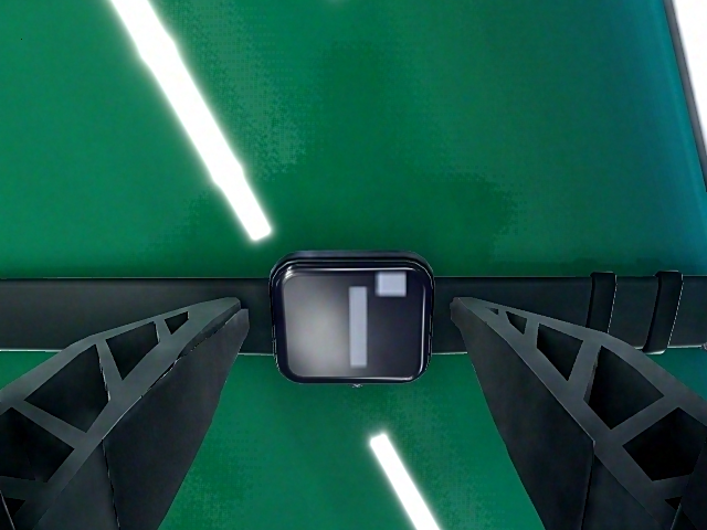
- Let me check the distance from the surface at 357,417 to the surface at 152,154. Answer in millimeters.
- 93 millimetres.
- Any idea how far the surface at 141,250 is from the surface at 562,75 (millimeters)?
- 113 millimetres.
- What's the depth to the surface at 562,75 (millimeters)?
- 113 millimetres.
